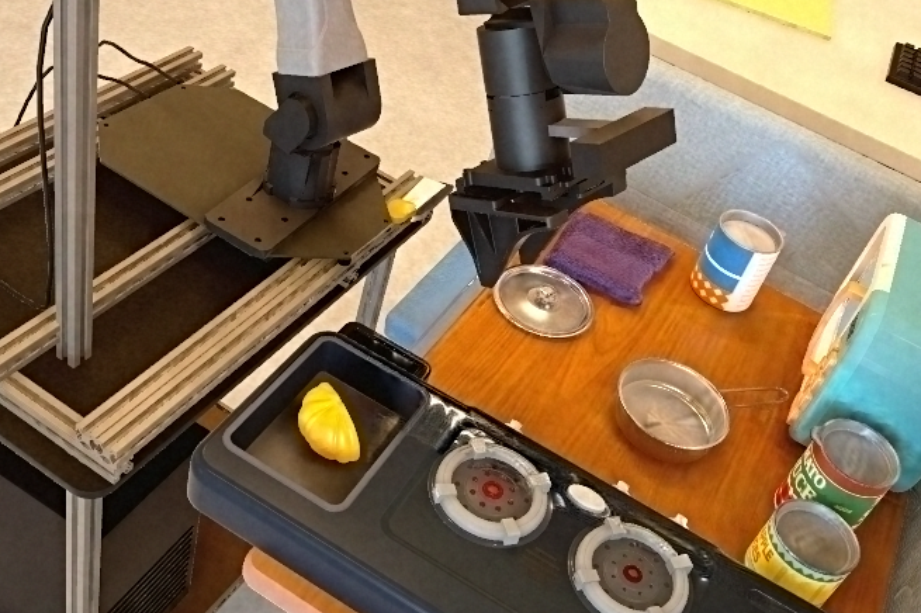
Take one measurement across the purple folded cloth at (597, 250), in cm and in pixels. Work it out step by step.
Actual span ≈ 10.1 cm
Opposite edges: (562, 233), (652, 278)
Span in pixels = √((652 − 562)² + (278 − 233)²) = 101 px
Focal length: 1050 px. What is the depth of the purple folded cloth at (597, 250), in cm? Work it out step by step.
Depth = focal length × actual span ÷ span in pixels = 1050 × 10.1 ÷ 101 = 105.0 cm
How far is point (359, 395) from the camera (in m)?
0.82
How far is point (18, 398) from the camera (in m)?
0.79
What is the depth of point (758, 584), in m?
0.74
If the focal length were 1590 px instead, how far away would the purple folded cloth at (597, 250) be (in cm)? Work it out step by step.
Depth = focal length × actual span ÷ span in pixels = 1590 × 10.1 ÷ 101 = 159.0 cm
